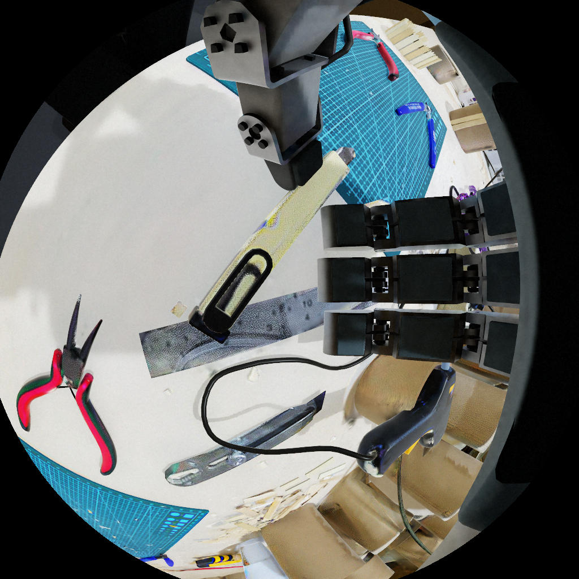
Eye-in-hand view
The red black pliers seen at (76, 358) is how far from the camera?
6.6 centimetres.
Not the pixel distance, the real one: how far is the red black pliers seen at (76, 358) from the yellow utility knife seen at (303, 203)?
14.7 centimetres.
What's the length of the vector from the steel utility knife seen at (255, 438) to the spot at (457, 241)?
17.0 centimetres.
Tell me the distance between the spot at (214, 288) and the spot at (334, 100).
16.3 centimetres.
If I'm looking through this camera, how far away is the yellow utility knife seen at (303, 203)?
10.6 centimetres.
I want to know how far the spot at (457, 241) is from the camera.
8.4 centimetres.
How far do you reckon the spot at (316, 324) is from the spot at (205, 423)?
9.2 centimetres.
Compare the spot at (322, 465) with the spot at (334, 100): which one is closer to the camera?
The spot at (334, 100).
